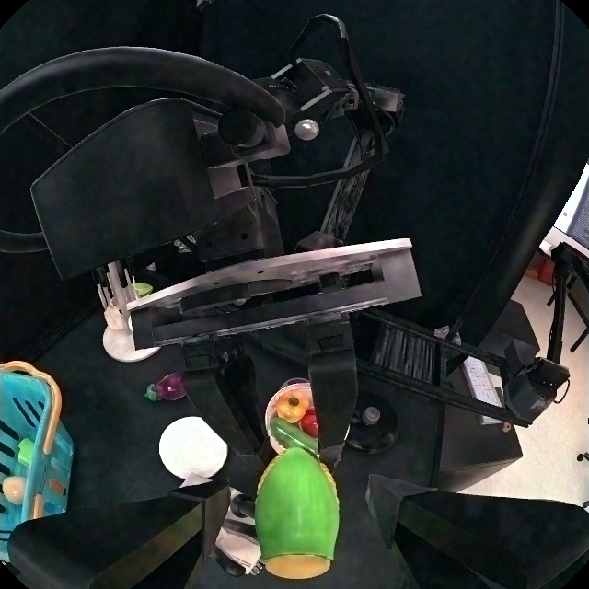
Q: Is it the point at 313,254 or the yellow-orange vegetable near 291,411 that's closer to the camera? Tell me briefly.
A: The nearer one is the point at 313,254.
Q: Is it the green toy near 289,516 or the point at 533,472 that's closer to the camera? Tell me briefly.
A: The nearer one is the green toy near 289,516.
Q: Is it the point at 372,540 or the point at 109,84 that's closer to the camera? Tell me briefly.
A: The nearer one is the point at 109,84.
Q: Is it the point at 80,134 or the point at 201,350 that's closer to the camera? Tell me briefly.
A: The nearer one is the point at 201,350.
Q: What's the camera depth reading for the point at 25,297 (mm)? Tell me briefly.
A: Its depth is about 334 mm.
Q: what's the real distance the point at 109,84 to the yellow-orange vegetable near 291,411
Measure in mm. Tell me briefly.
A: My estimate is 382 mm.
